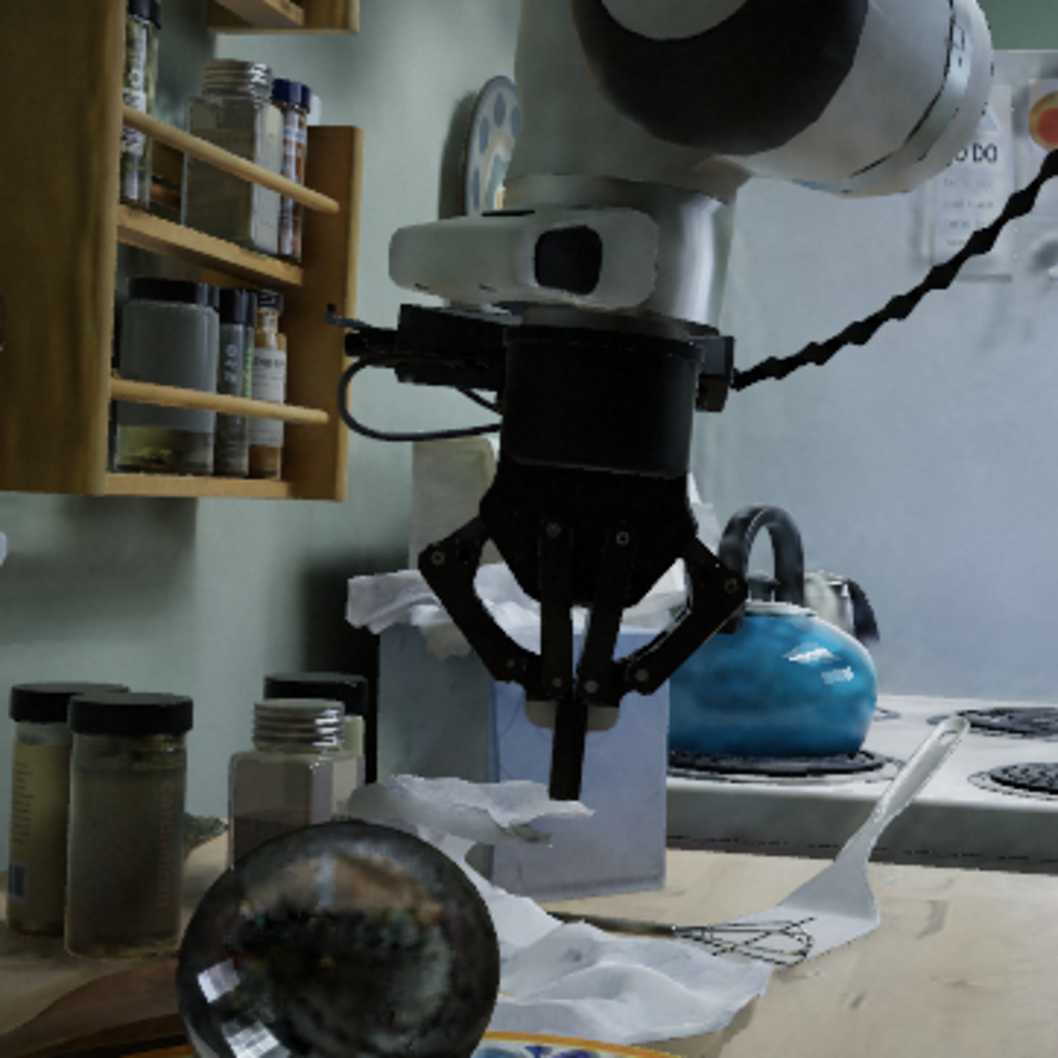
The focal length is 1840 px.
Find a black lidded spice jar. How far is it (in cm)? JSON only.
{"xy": [138, 828], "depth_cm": 76.3}
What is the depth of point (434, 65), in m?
1.554
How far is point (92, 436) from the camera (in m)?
0.827
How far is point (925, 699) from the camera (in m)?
1.999
